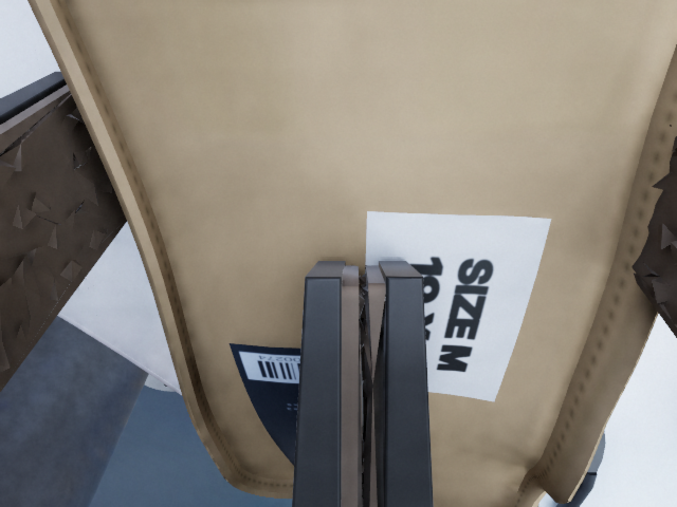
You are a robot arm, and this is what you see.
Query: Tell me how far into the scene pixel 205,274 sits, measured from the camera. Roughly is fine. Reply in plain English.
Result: The depth is 8 cm.
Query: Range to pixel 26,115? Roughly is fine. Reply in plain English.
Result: It's roughly 6 cm from the lens.
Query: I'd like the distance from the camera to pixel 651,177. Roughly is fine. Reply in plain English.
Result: It's about 6 cm away.
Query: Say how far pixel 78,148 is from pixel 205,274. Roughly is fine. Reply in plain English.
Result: My estimate is 3 cm.
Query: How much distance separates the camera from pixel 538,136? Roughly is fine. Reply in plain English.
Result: The camera is 6 cm from pixel 538,136.
